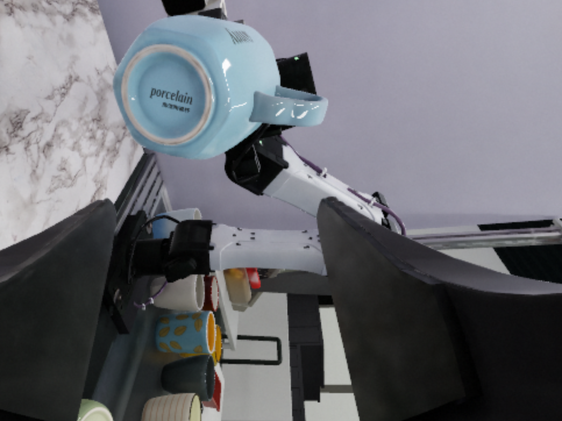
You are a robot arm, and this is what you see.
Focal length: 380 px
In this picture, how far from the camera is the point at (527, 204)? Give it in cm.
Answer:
about 99.7 cm
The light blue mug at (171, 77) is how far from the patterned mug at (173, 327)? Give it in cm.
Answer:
about 67.2 cm
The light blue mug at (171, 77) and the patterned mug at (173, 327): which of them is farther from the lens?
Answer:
the patterned mug
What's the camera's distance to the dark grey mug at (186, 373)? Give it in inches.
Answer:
about 29.9 in
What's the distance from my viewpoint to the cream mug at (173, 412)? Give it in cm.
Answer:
about 65.9 cm
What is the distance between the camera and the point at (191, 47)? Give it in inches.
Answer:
about 6.6 in
